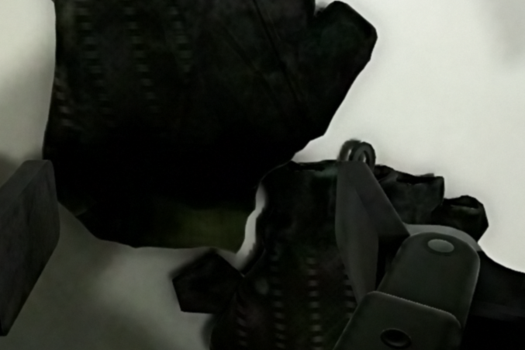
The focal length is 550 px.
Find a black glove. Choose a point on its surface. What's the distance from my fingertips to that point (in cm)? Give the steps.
Where the fingertips would meet: pixel (197, 187), depth: about 14.0 cm
Black glove: pixel (140, 80), depth: about 21.2 cm
Ahead = object depth - fingertip depth = 21.2 - 14.0 = 7.2 cm
Right of the fingertips: about -2.6 cm
Down from the fingertips: about -3.6 cm
Total distance = sqrt(ahead^2 + right^2 + down^2) = sqrt(7.2^2 + (-2.6)^2 + (-3.6)^2) = 8.5 cm
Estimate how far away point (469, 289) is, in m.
0.077
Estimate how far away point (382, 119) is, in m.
0.247
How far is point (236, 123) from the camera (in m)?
0.217
